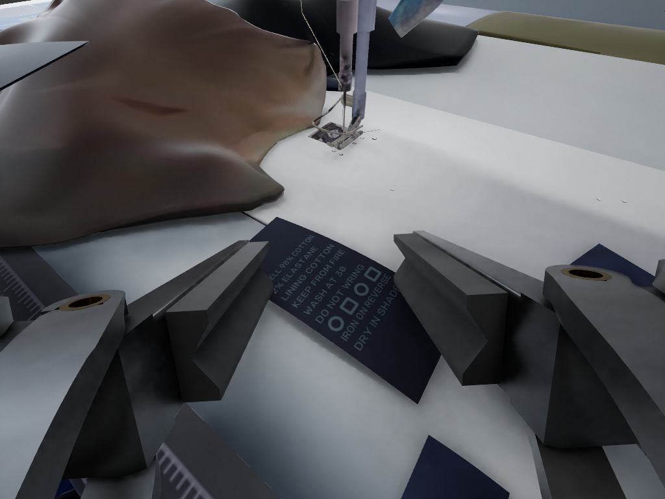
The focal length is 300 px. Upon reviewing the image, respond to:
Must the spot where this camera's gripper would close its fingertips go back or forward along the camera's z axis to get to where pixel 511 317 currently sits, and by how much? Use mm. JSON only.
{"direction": "back", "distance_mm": 65}

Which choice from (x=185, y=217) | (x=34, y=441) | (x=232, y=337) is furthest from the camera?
(x=185, y=217)

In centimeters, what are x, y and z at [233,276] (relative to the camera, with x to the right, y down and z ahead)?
(-2.4, 0.7, 7.3)

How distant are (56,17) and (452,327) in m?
0.338

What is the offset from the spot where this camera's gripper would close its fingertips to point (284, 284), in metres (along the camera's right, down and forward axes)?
(-0.020, 0.010, 0.005)

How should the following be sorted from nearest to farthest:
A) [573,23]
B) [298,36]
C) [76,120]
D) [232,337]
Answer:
1. [232,337]
2. [76,120]
3. [298,36]
4. [573,23]

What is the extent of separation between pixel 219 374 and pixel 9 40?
35.0cm

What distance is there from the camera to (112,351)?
0.036 metres

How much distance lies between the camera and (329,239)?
139 millimetres

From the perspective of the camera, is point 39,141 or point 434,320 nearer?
point 434,320

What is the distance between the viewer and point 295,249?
13.7cm

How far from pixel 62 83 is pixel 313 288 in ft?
0.717

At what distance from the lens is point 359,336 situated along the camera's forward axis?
10.9cm

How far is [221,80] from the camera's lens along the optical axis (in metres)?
0.206

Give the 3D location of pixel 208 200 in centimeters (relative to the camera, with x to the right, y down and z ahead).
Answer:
(-6.4, -2.5, 15.3)

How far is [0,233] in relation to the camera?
0.484ft

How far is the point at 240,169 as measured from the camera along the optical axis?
0.564 feet

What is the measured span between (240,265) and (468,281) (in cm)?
5.7

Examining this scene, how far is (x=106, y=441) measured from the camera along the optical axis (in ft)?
0.145

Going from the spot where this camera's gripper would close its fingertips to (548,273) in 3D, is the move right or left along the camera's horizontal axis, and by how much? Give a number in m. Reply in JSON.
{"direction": "right", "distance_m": 0.033}

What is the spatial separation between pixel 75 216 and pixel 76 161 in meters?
0.041

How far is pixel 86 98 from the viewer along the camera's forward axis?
0.608ft

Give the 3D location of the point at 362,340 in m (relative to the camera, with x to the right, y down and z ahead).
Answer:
(0.011, 0.033, 0.108)

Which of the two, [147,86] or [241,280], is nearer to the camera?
[241,280]

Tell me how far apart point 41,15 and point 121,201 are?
0.774ft

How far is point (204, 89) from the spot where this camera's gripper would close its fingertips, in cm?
16.6

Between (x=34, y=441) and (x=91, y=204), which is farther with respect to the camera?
(x=91, y=204)
